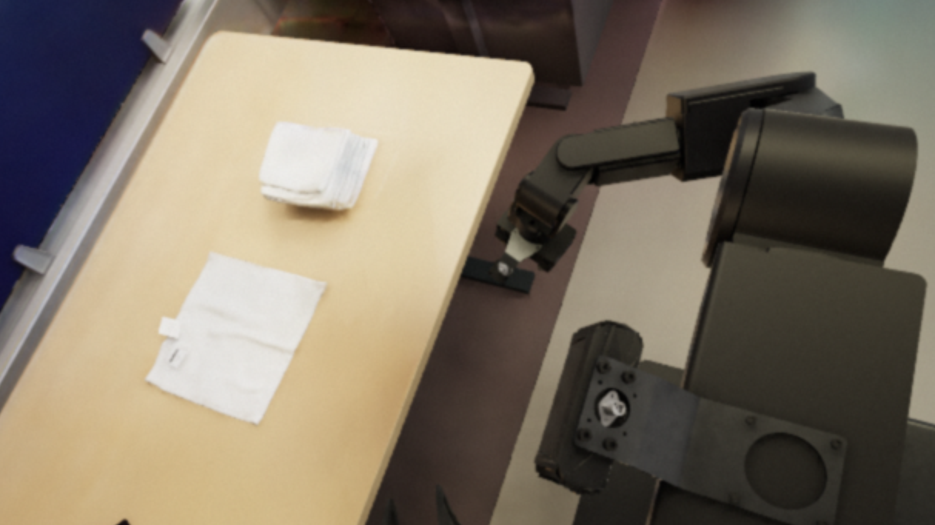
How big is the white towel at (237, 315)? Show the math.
Actual size ≈ 29.6 cm
Endpoints: (196, 403), (261, 266)
Size in pixels = √((261 - 196)² + (403 - 266)²) = 152 px
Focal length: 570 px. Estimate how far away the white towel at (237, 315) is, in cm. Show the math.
Distance from the camera = focal length · actual size / size in pixels = 570 · 29.6 / 152 = 111.0 cm
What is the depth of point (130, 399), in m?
1.15
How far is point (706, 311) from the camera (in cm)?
34.8
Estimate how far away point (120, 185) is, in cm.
135.2
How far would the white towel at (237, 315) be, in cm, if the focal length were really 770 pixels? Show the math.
Distance from the camera = focal length · actual size / size in pixels = 770 · 29.6 / 152 = 149.9 cm
